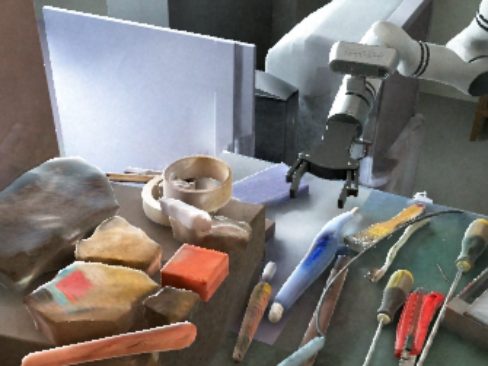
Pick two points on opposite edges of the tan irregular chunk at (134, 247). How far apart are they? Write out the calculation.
Real span ≈ 8.7 cm
Endpoints: (90, 237), (161, 253)
Apparent span = √((161 − 90)² + (253 − 237)²) = 73 px
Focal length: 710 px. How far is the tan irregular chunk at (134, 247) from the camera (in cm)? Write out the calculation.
Distance from the camera = focal length × real span / apparent span = 710 × 8.7 / 73 = 84.6 cm
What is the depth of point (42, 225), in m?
0.840
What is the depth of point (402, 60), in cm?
116.3
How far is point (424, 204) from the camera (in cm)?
121.8
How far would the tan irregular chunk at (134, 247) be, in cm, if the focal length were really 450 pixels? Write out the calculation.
Distance from the camera = focal length × real span / apparent span = 450 × 8.7 / 73 = 53.6 cm
